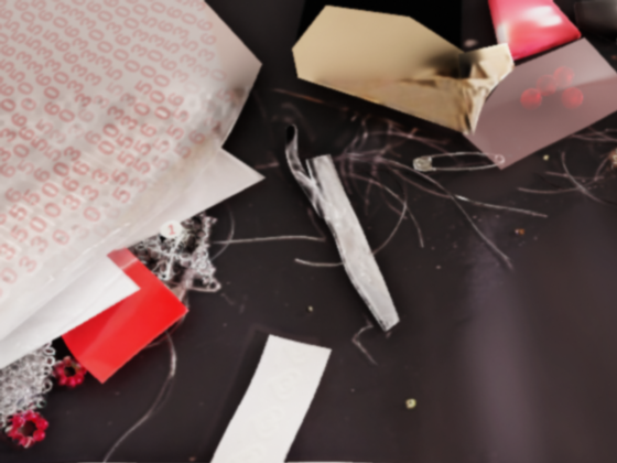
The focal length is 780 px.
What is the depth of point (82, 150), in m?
0.30
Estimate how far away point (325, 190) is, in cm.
29.9
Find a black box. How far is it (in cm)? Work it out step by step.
Location: (425, 68)
Opposite edges: (302, 12), (501, 79)
Size in the image = √((501 − 302)² + (79 − 12)²) = 210 px
True size ≈ 8.8 cm
Distance = focal length × true size / size in the image = 780 × 8.8 / 210 = 32.7 cm
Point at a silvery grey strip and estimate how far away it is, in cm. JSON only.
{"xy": [374, 290], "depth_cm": 27.9}
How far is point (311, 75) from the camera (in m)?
0.31
